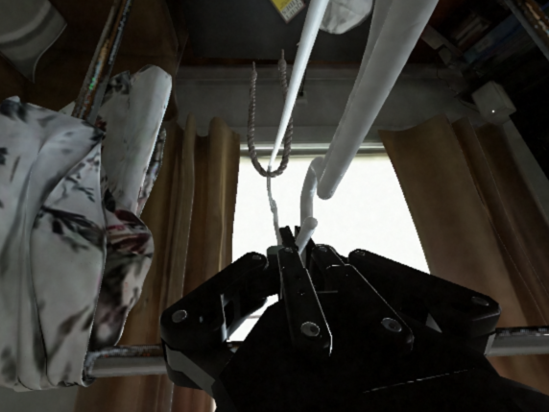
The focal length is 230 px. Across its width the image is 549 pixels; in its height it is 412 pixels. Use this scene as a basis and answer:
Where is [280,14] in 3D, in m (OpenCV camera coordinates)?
(0.022, -0.836, 0.960)

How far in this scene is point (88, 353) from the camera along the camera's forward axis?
7.11 inches

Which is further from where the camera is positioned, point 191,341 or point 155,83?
point 155,83

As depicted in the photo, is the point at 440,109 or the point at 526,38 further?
the point at 440,109

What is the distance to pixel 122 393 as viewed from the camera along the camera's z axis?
2.594 ft

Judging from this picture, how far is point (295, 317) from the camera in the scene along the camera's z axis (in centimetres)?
7.6

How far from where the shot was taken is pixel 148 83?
0.298 m

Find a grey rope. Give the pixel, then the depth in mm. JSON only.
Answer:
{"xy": [257, 167], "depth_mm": 367}

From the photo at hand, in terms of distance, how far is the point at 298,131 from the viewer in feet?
4.622

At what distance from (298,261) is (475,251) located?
4.334 feet

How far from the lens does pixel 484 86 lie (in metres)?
1.311

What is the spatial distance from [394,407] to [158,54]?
1.479 m

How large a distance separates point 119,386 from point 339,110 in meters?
1.815

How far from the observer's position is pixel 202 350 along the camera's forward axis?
3.01 inches

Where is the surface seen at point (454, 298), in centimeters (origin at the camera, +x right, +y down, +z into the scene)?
(6.9, 3.5, 9.4)

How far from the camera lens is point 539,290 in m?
1.006

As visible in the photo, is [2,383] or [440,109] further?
[440,109]

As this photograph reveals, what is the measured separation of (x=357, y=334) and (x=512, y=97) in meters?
1.825

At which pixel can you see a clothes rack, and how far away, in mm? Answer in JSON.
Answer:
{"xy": [102, 73], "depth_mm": 284}

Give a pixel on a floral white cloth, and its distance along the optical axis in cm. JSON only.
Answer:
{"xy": [105, 192], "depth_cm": 22.8}

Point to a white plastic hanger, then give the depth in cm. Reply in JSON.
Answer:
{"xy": [383, 53], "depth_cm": 4.4}
